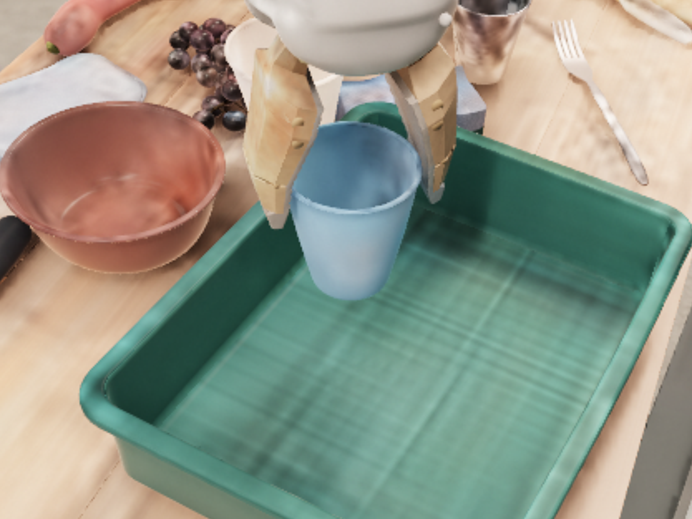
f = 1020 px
The distance between the camera and the reddish-brown bowl @ <75, 163> comes out to 31 in.
The camera is separated from pixel <72, 358> by 27 in.
The scene depth at the green bin @ <387, 493> is 24 in.
Seen from the camera, the orange red chili pepper @ <72, 22> lies at a depth of 36 in.
The distance between the lens and the blue cup @ <332, 221> is 22 in.
The estimated depth of pixel <380, 383> from the camera is 26 in.
The depth of pixel <573, 14> is 39 in.
Comparing pixel <410, 458> and pixel <37, 214>, the smaller distance from the camera belongs to pixel <410, 458>.
